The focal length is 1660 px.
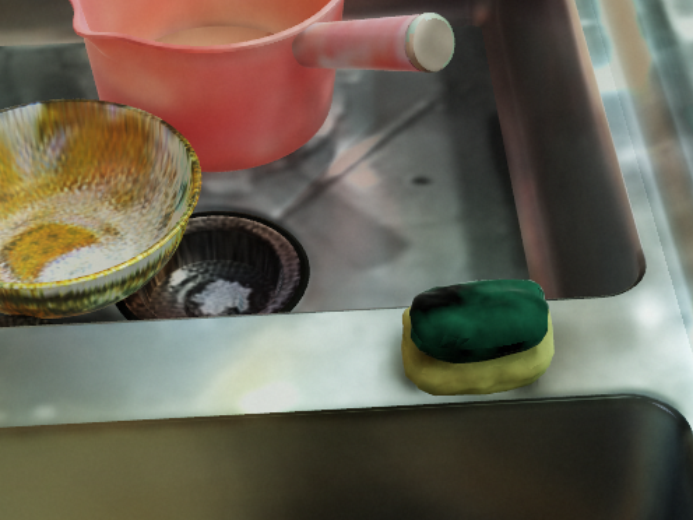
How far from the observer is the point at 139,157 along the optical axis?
102.9cm

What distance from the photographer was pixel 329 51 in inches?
38.10

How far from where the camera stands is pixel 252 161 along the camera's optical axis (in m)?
1.051

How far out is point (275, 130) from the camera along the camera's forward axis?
3.415ft

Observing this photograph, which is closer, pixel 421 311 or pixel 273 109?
pixel 421 311

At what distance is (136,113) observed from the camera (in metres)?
1.018

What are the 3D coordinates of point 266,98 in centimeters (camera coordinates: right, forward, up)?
(-4.9, 101.6, 9.9)

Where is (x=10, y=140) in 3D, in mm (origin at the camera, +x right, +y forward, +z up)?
(-207, 1030, 74)

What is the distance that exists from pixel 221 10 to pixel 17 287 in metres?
0.326

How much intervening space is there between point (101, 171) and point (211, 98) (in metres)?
0.090

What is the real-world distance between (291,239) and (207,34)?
0.209 m

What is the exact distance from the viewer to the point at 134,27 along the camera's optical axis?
1.129m

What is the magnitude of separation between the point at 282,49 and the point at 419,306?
385 millimetres

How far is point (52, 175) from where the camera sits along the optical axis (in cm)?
104.1

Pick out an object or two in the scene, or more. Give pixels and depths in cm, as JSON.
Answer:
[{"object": "yellow white bowl", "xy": [56, 168], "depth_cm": 104.1}]

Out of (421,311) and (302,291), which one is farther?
(302,291)

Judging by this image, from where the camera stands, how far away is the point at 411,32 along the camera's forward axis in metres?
0.908

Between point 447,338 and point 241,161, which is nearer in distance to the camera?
point 447,338
